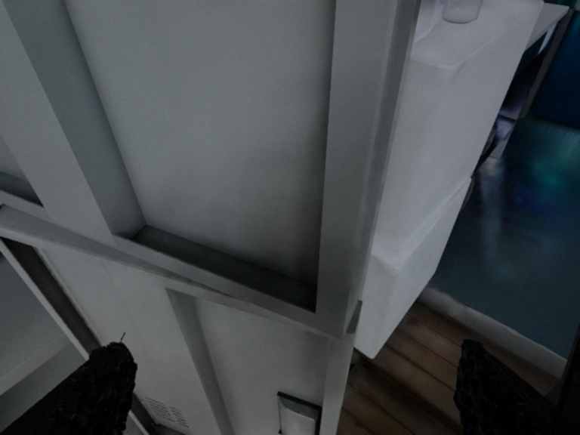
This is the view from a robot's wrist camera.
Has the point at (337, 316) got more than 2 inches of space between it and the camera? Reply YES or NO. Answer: YES
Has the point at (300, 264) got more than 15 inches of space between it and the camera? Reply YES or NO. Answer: NO
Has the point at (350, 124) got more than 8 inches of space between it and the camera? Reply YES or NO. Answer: NO
